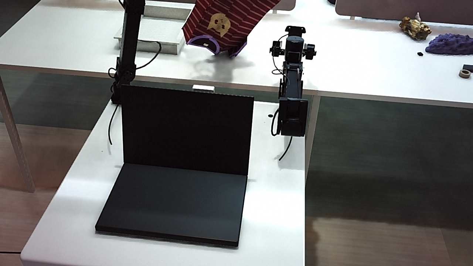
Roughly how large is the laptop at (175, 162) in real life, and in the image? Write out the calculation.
Actual span ≈ 41.0 cm
Opposite edges: (167, 239), (184, 89)
Span in the image = sqrt((184 - 167)^2 + (239 - 89)^2) = 151 px
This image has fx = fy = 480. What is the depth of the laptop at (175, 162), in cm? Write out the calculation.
Depth = focal length * actual span / span in the image = 480 * 41.0 / 151 = 130.3 cm
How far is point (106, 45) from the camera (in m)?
2.080
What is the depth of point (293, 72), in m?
1.564
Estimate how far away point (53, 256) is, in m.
1.194
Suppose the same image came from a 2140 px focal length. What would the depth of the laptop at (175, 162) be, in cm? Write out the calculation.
Depth = focal length * actual span / span in the image = 2140 * 41.0 / 151 = 581.1 cm
